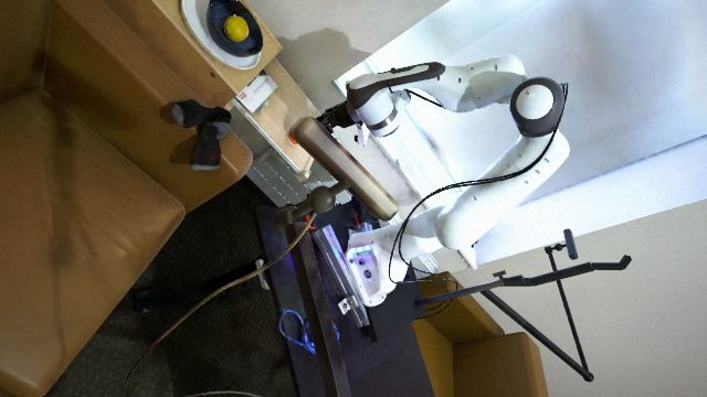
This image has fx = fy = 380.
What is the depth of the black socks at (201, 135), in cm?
96.2
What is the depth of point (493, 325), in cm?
213.8
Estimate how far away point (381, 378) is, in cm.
111.9
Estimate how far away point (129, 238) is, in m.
0.959
